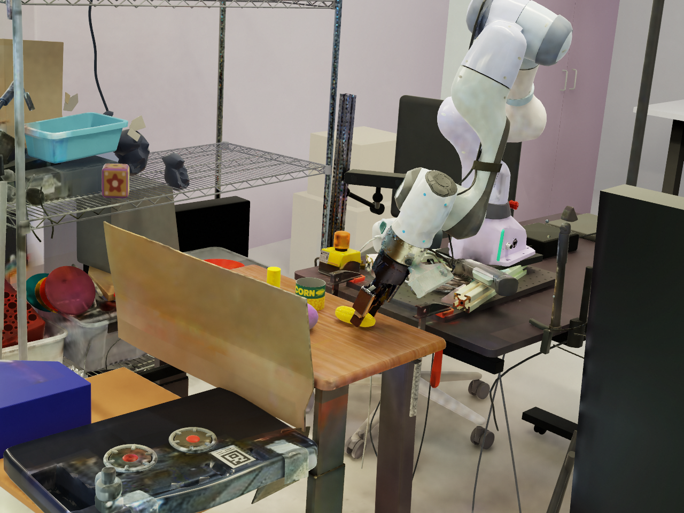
Looking through the camera, the clamp located at (440,308) is about 221 cm away.
For the spot at pixel (340,218) versus the brown cardboard sheet located at (266,356), closer to the camera is the brown cardboard sheet located at (266,356).
In this photo, of the dark grey pole located at (642,124) and the spot at pixel (351,388), the more distant one is the spot at pixel (351,388).
The estimated depth of the spot at pixel (522,0) from the camera is 207 cm.
